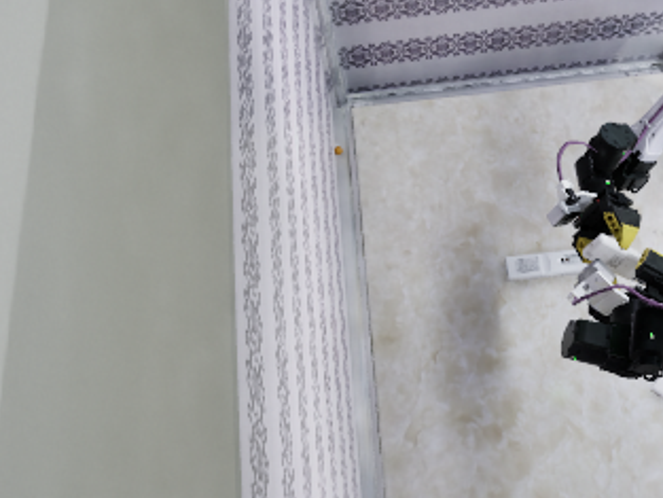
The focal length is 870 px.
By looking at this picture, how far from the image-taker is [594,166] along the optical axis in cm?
142.1

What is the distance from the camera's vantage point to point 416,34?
1806 mm

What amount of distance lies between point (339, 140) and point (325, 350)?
71.5cm

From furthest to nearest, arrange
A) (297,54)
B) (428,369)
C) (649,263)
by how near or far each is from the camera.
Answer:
(428,369) → (297,54) → (649,263)

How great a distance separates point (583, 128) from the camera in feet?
5.843

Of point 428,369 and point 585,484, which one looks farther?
point 428,369

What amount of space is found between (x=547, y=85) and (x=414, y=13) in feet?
1.198

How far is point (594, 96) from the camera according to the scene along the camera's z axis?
1815 millimetres

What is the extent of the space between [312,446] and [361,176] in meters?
0.891

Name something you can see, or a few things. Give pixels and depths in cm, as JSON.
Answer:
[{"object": "long white remote control", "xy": [572, 265], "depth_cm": 161.2}]

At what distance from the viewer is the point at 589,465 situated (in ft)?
4.772

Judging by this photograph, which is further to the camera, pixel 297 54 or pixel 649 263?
pixel 297 54

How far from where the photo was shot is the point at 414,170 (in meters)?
1.784

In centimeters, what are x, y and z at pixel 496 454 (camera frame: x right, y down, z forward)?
(28.8, 36.0, 148.6)

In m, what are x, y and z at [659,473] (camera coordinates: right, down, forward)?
(0.562, 0.385, 1.431)

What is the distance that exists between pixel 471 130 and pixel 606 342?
0.738 meters

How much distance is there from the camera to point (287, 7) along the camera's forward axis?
128.6cm

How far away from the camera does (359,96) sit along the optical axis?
1954mm
